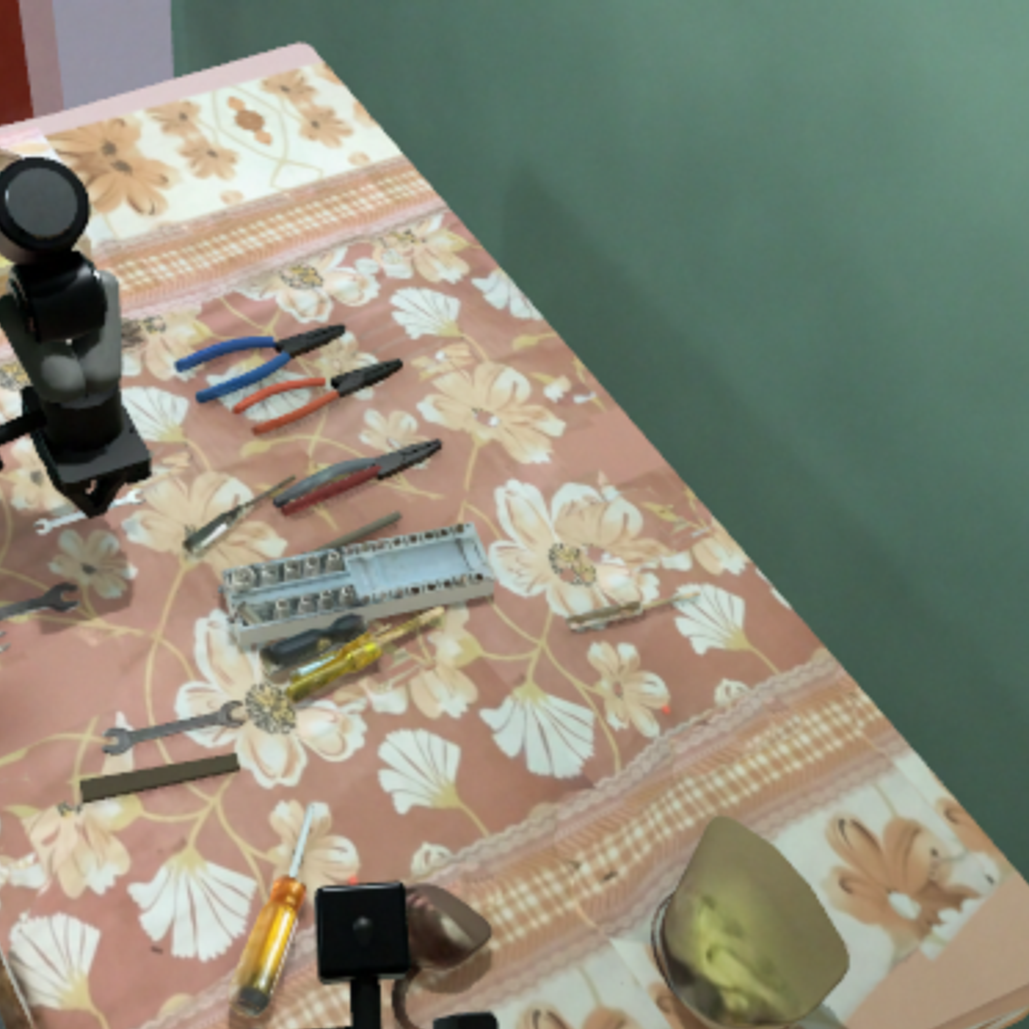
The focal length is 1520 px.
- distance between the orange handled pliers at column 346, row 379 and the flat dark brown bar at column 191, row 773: 1.3 ft
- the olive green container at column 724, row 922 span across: 0.4 ft
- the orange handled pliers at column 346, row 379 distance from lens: 4.4 ft
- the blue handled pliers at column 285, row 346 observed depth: 4.4 ft
